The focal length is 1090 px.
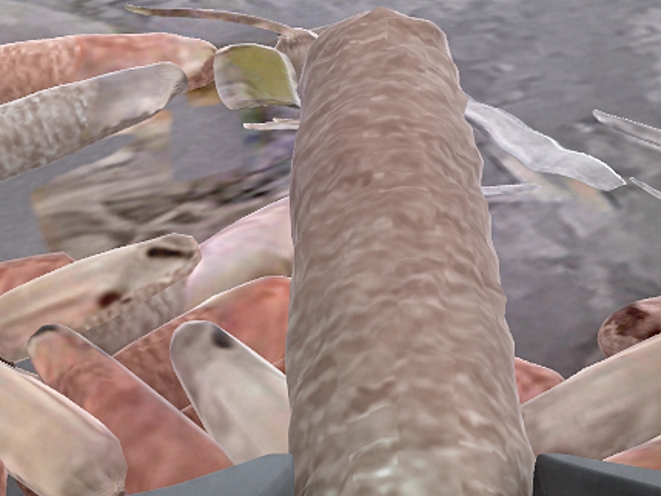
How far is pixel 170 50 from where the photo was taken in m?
0.367

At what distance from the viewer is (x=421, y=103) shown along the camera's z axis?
0.142m

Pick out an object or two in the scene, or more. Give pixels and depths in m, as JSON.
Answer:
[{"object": "pale husk leaf", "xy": [566, 164], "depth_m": 0.340}, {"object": "small husk shred", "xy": [640, 128], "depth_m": 0.358}, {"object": "olive-yellow husk fragment", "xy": [255, 74], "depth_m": 0.357}]

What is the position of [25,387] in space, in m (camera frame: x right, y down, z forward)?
(-0.066, 0.030, 0.236)

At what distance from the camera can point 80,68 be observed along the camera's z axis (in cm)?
36.1

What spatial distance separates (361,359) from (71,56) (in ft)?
0.914

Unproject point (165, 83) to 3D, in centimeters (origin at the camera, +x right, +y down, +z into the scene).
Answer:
(-5.3, -5.3, 35.4)

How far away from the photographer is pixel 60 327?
0.262 meters

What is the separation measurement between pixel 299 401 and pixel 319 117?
4.9 centimetres

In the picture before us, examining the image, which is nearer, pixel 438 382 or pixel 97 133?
pixel 438 382

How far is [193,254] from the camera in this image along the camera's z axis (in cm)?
27.9

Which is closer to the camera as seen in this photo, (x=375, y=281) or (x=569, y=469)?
(x=569, y=469)

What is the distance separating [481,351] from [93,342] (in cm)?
17.6

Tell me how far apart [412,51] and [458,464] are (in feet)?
0.235

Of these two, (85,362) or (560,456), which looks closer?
(560,456)

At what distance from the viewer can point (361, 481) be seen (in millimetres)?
96

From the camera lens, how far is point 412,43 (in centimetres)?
15.6

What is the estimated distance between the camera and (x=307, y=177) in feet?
0.451
